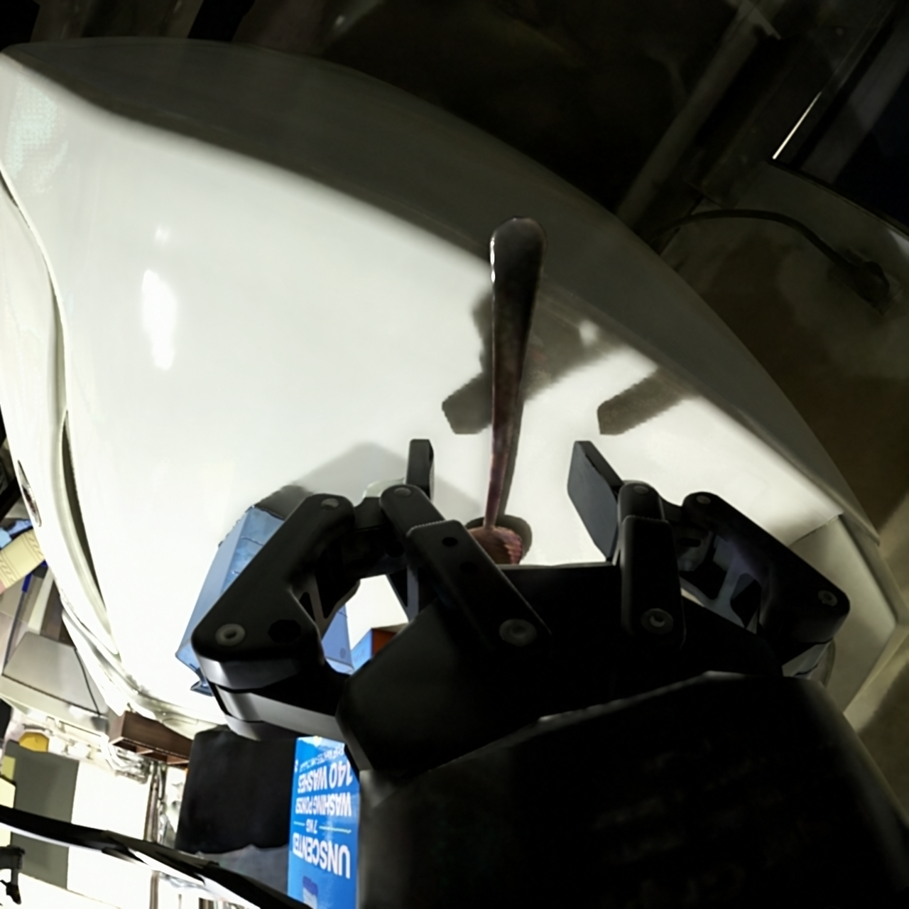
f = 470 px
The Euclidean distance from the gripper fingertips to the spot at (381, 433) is 5 centimetres.
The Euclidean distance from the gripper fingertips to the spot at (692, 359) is 11 centimetres.
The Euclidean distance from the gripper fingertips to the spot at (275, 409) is 8 centimetres.
